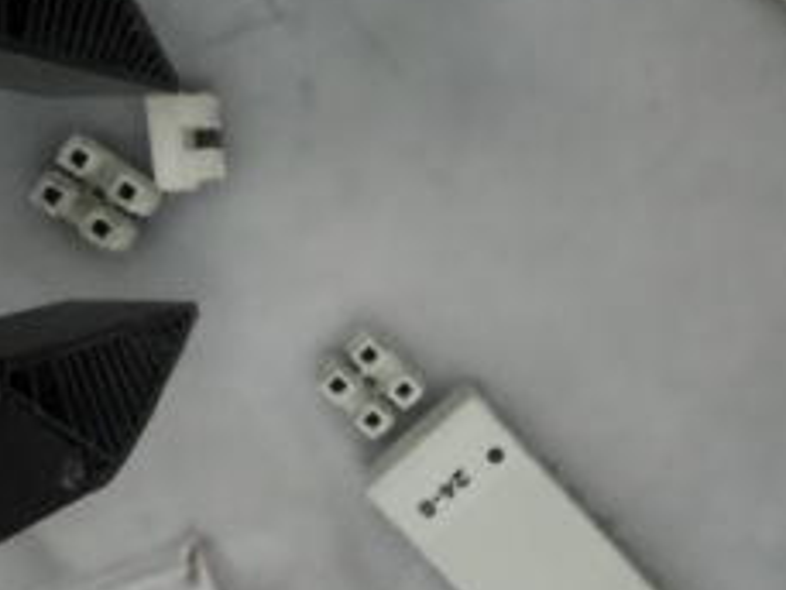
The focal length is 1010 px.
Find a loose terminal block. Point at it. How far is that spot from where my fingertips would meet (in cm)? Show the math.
Where the fingertips would meet: pixel (126, 199), depth ≈ 19.5 cm
Loose terminal block: pixel (56, 193), depth ≈ 22.8 cm
Ahead = object depth − fingertip depth = 22.8 − 19.5 = 3.3 cm
Right of the fingertips ≈ -2.7 cm
Down from the fingertips ≈ -0.5 cm
Total distance = √(ahead² + right² + down²) = √(3.3² + (-2.7)² + (-0.5)²) = 4.3 cm
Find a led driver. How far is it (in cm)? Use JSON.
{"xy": [465, 529], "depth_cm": 24.3}
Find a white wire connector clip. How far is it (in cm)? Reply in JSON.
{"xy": [180, 121], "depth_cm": 22.4}
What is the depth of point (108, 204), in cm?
23.5
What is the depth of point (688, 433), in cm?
26.7
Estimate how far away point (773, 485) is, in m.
0.27
